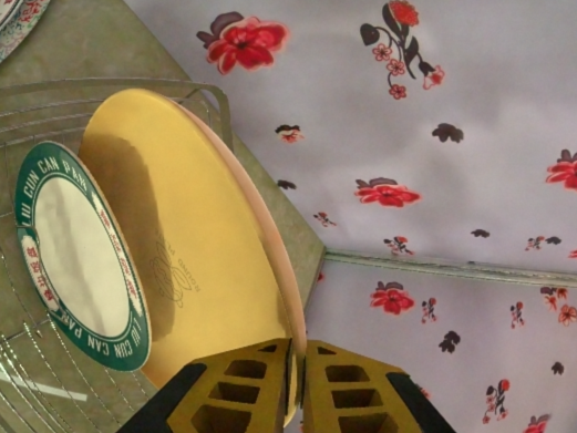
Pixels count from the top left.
Getting the TCP in line with the wire dish rack located at x=109, y=81 takes 145 millimetres to the left and 132 millimetres up.
The forward offset of the wire dish rack located at x=109, y=81 from the gripper's fingertips along the approach axis is 91 millimetres.
